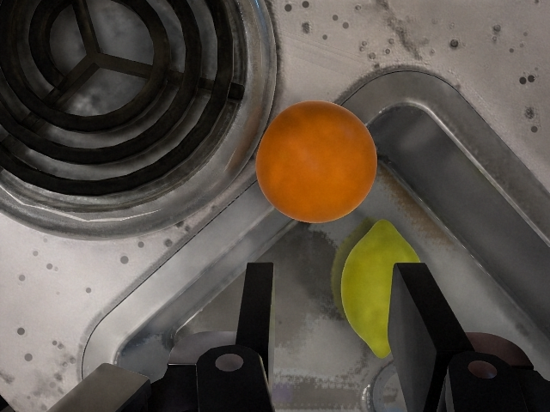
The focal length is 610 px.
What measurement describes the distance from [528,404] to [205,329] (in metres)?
0.217

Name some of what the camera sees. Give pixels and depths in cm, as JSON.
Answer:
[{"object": "orange fruit", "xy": [314, 170], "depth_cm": 19.6}]

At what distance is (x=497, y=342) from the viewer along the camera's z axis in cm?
11.7

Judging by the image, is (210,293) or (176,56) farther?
(210,293)

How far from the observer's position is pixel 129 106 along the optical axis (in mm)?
220

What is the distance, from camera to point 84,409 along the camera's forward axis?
0.308ft

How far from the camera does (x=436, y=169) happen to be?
0.884ft

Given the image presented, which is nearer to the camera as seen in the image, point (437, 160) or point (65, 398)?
point (65, 398)

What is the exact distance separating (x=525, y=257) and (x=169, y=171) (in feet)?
0.506

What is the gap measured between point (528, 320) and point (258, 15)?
19.8cm

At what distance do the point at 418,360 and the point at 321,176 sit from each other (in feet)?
0.283

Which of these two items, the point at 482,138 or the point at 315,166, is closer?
the point at 315,166

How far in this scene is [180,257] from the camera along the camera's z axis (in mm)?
235

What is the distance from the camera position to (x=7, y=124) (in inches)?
8.64

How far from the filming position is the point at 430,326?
0.384 feet

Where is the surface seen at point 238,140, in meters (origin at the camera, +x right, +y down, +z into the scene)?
(-0.013, -0.024, 0.227)

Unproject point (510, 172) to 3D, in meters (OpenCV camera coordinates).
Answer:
(0.091, -0.013, 0.238)

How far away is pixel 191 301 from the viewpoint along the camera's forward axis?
0.899 ft
